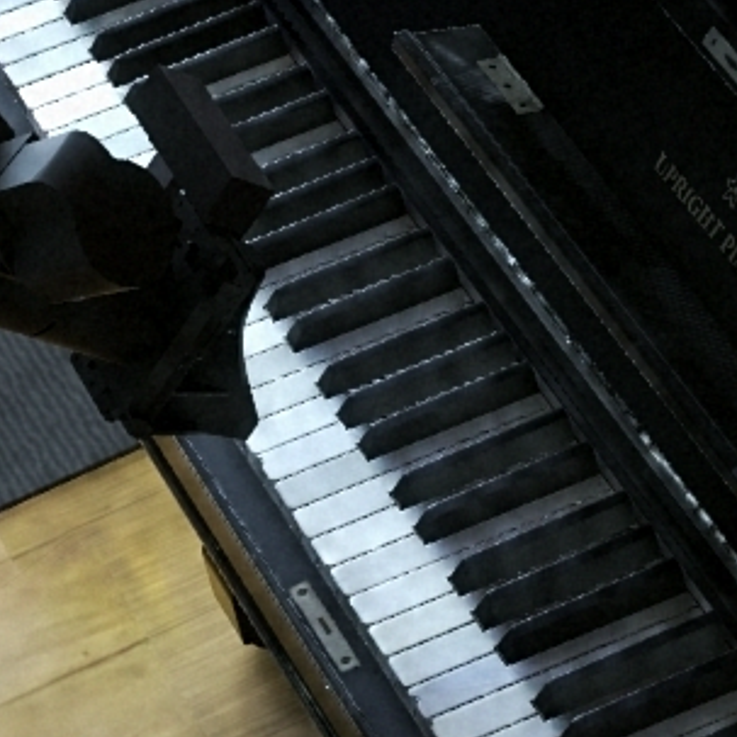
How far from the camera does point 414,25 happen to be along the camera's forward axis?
2258 mm

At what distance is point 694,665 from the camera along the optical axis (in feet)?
6.648

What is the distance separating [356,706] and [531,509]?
0.452 feet

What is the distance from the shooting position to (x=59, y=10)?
97.53 inches

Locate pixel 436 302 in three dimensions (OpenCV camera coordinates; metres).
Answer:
(0.035, -0.034, 2.243)

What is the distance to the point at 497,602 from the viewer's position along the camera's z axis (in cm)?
205.9

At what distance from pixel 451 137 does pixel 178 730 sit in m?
0.954

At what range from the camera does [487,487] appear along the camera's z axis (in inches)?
83.30

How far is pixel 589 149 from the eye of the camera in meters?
2.127

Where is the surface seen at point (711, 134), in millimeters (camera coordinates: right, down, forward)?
(164, -111, 2061)

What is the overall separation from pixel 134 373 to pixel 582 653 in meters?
0.259

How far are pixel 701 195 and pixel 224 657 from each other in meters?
1.129

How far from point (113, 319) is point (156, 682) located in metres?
1.201

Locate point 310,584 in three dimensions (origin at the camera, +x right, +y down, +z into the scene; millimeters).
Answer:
(-29, 107, 2127)

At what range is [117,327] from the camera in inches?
76.34

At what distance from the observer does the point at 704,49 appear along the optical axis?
6.589 feet

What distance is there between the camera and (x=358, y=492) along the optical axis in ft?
7.036
